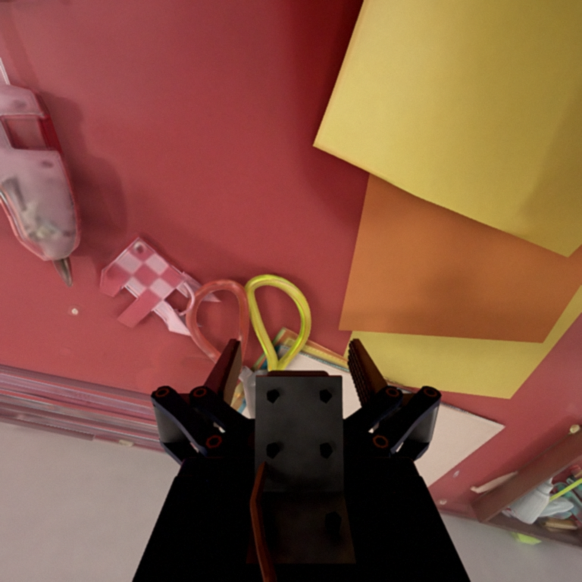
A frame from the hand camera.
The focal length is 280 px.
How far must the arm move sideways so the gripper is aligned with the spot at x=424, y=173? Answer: Roughly 3.5 inches to the right.
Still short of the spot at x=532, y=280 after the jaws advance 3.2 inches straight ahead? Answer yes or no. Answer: no
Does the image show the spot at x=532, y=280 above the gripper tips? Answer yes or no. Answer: Yes.
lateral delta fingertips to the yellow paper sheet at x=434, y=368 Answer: Something like 5.9 inches to the right.
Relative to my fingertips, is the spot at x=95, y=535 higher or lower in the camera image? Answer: The spot at x=95, y=535 is lower in the camera image.
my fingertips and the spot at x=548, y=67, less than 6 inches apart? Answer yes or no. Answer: no
